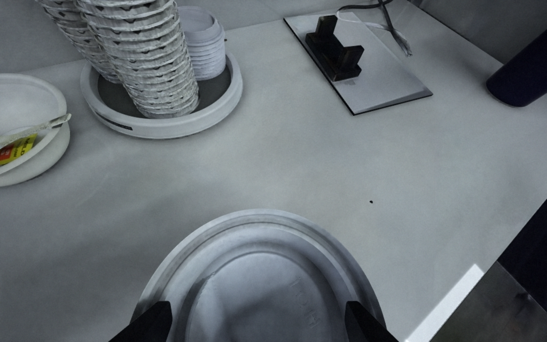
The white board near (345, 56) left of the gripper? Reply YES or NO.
NO

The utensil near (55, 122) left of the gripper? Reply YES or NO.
YES

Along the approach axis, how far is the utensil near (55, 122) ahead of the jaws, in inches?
Something like 6.5 in.

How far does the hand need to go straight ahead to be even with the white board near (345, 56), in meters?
I'd say 0.348 m.

